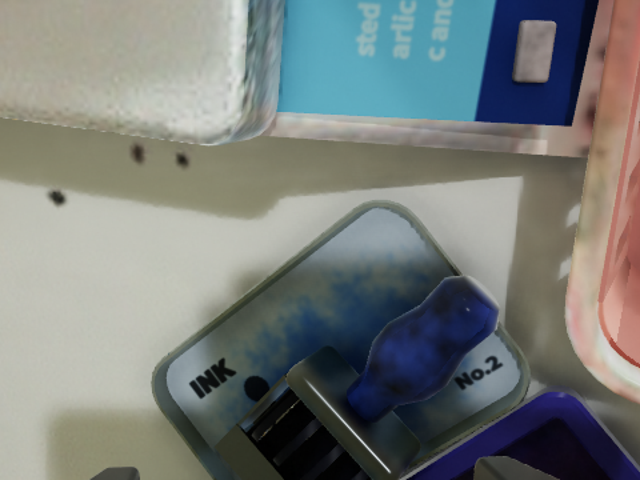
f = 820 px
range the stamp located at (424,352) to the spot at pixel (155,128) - 3.7 inches.
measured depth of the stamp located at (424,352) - 8.1 inches.
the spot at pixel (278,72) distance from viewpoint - 6.1 inches.
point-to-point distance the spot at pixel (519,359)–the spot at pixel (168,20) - 5.1 inches.
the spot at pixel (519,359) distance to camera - 8.6 inches.
